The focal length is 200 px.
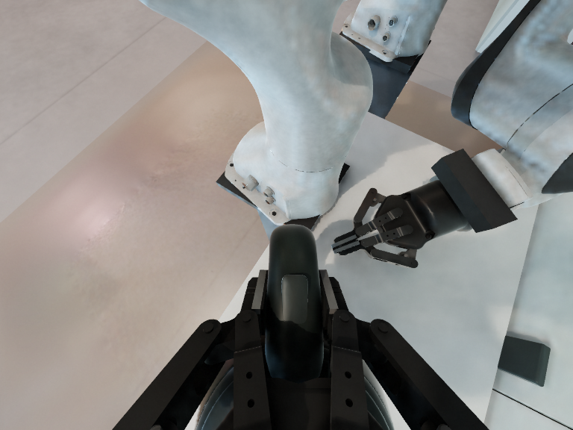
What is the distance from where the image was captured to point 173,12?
0.317 ft

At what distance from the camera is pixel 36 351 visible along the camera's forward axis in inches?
37.92

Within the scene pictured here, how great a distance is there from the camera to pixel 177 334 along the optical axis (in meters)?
0.988

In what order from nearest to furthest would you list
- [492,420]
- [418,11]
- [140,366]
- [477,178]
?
[477,178] → [492,420] → [418,11] → [140,366]

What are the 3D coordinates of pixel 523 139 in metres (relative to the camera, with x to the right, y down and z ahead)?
(0.253, -0.080, 0.218)

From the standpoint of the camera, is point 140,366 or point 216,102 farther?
point 216,102

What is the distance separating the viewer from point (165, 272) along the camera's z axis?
1.080 meters

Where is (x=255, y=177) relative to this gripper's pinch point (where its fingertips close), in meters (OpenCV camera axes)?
(-0.055, -0.112, 0.182)

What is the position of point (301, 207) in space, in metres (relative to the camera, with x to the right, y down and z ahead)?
(0.024, -0.013, 0.330)

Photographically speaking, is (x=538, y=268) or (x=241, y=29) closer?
(x=241, y=29)

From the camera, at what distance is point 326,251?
14.46 inches

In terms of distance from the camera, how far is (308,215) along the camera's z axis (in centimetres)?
36.2

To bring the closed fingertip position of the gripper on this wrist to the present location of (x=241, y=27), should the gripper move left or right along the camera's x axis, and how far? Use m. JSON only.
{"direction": "left", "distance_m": 0.027}

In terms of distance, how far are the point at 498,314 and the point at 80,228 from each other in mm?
1728

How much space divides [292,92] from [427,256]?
1.213 feet

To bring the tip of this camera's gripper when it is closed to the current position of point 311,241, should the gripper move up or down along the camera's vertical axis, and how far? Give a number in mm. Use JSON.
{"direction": "up", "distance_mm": 32}

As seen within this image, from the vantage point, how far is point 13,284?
1.060 m

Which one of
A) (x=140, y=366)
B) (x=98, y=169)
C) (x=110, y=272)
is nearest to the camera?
(x=140, y=366)

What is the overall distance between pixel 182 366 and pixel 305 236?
0.323ft

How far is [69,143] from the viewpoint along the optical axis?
1.345 meters

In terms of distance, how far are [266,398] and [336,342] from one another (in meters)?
0.039

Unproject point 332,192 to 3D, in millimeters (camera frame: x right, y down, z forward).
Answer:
(76, -38, 338)

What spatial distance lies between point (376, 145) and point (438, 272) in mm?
272

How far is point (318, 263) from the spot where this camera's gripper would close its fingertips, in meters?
0.221

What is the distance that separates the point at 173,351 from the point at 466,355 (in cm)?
112.4

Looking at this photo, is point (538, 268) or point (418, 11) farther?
point (418, 11)

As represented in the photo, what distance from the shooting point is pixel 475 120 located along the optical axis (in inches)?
10.24
